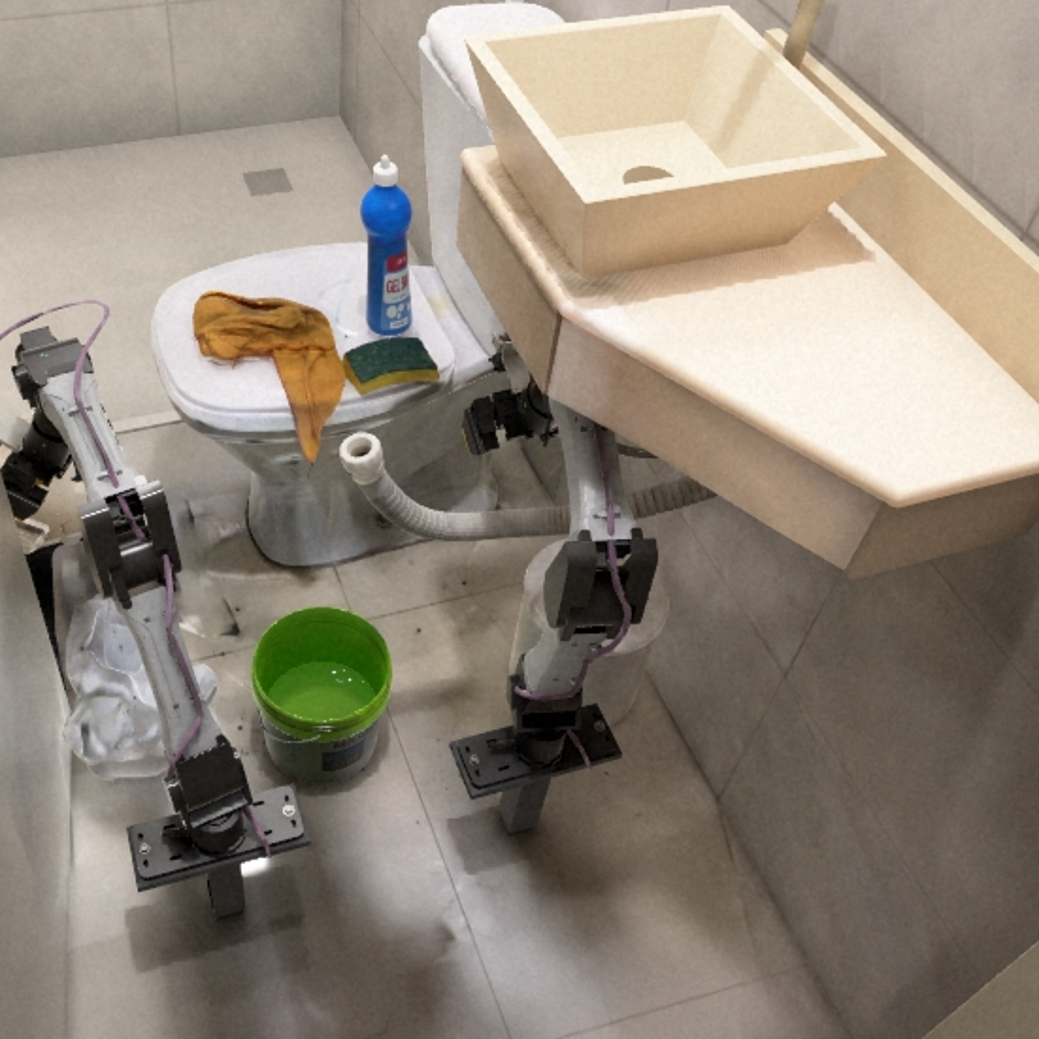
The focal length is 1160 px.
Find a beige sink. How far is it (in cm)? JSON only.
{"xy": [830, 261], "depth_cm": 109.2}
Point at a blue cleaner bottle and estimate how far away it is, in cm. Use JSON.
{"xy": [383, 202], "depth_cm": 152.6}
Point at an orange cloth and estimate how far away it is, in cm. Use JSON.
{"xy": [295, 336], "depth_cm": 164.0}
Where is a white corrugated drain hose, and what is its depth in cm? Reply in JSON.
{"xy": [525, 523], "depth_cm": 146.4}
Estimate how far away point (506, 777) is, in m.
1.466
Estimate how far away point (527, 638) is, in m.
1.690
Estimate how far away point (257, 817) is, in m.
1.415
